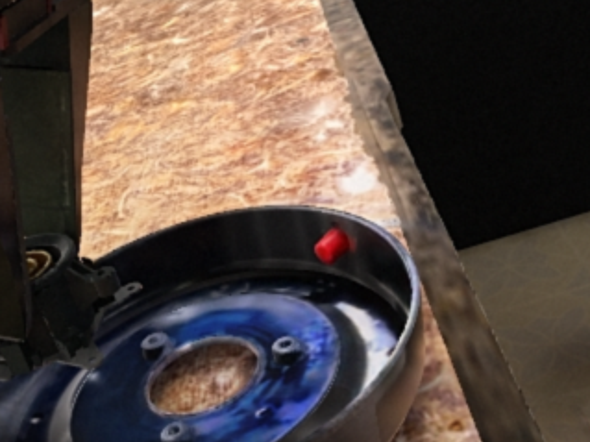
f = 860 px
Of the two, pixel 561,137 and pixel 326,235, the one nearest the camera is pixel 326,235.
Between the black kettle base connector located at 82,306 and the kettle bottom cover located at 339,289, the one closer to the camera is the black kettle base connector.
Along the camera's viewing axis, pixel 65,171 is 25cm out.
Comparing pixel 143,370 with pixel 387,50, the nearer to the camera is pixel 143,370.
The estimated depth of pixel 500,143 from the camera is 202cm.
From where the picture was taken, pixel 478,150 is about 203cm away.
The estimated distance from the black kettle base connector located at 82,306 to the kettle bottom cover located at 339,289 is 11cm.
